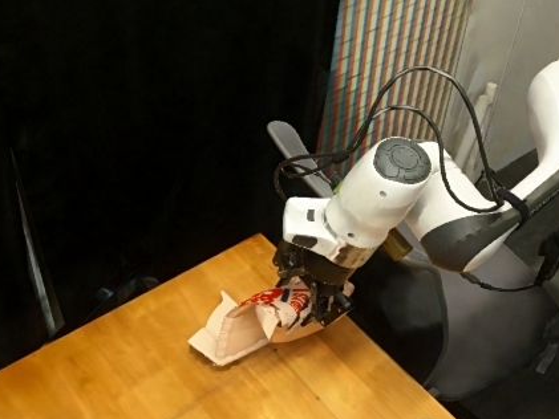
Is the pink shirt at (x=237, y=332) further away from the camera than the surface at (x=503, y=169)? (Y/N)
N.
Is the surface at (x=105, y=184) further away from the camera than the surface at (x=466, y=7)? (Y/N)
N.
Is the surface at (x=124, y=113) further away from the camera than the surface at (x=227, y=133)? (Y/N)
N.
